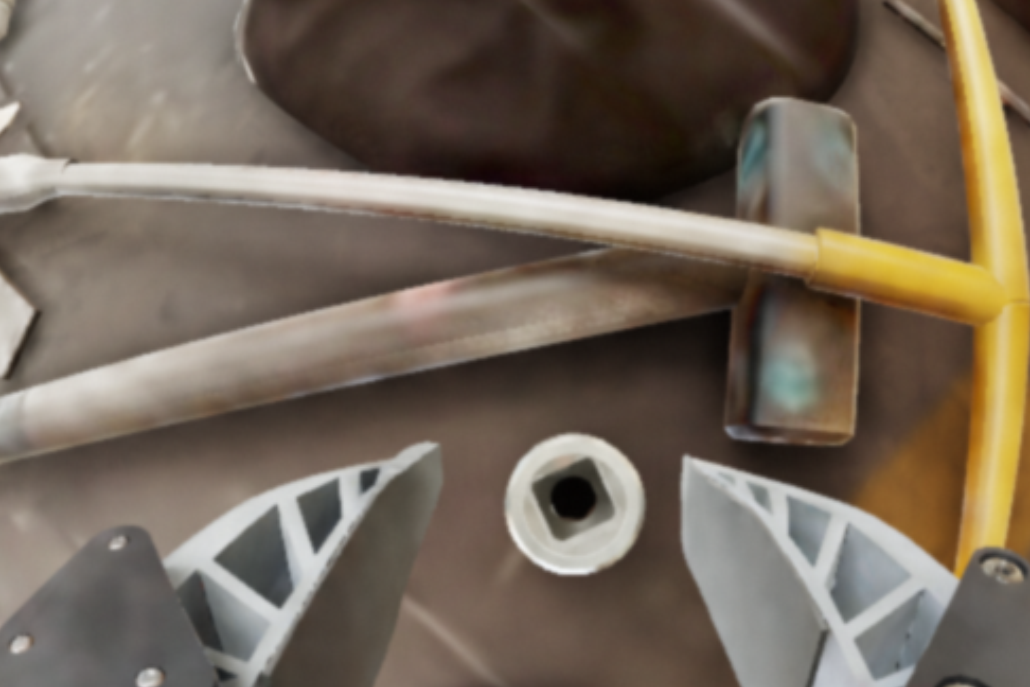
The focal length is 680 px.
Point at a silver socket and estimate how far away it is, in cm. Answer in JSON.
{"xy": [541, 545], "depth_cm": 11.1}
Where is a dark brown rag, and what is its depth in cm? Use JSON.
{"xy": [571, 66], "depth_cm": 13.4}
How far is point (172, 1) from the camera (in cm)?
17.0
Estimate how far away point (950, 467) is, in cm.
14.8
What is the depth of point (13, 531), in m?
0.15
